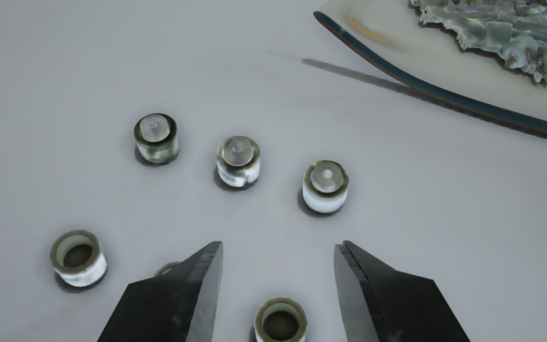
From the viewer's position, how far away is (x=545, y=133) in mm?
201

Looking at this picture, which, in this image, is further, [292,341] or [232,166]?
[232,166]

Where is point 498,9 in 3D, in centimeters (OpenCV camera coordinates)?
(9.2, -6.6, 22.6)

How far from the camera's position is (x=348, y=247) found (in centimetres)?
11.7

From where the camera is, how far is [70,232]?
0.168 m

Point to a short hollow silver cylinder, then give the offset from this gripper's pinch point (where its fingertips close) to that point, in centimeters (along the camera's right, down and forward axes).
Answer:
(80,248), offset (-6.1, 0.5, 4.4)

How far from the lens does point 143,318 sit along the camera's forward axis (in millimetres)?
81

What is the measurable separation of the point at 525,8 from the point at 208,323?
0.649ft

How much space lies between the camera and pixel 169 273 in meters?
0.098

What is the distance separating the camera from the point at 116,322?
80mm

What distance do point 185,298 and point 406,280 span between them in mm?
36

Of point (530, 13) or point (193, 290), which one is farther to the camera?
point (530, 13)

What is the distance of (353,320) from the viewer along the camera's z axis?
0.320 ft

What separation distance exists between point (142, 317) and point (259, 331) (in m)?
0.075

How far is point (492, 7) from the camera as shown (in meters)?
0.229

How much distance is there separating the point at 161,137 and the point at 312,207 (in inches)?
2.22

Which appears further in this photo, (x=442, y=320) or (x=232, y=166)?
(x=232, y=166)

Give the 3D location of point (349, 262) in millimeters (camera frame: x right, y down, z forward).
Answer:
(15, 18, 105)
